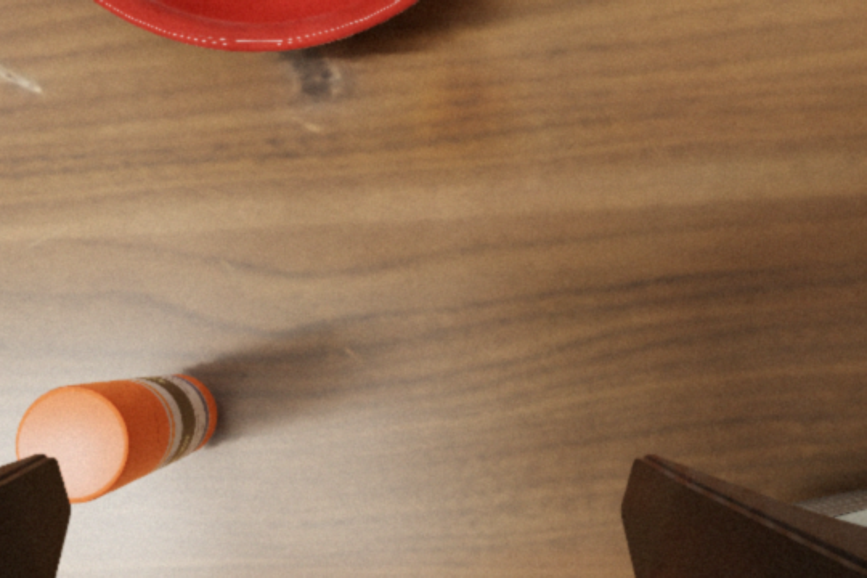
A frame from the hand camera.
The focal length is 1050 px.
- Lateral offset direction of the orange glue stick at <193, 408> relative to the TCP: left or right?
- Left.
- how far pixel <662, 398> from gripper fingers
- 0.214 metres.
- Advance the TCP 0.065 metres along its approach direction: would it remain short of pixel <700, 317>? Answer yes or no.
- Yes.
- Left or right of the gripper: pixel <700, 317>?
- Right.
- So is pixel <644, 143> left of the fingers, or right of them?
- Right.
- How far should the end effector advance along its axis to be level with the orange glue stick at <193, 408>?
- 0.115 metres.
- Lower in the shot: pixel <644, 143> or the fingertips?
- The fingertips.
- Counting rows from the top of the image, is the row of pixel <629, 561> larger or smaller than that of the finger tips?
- Larger.
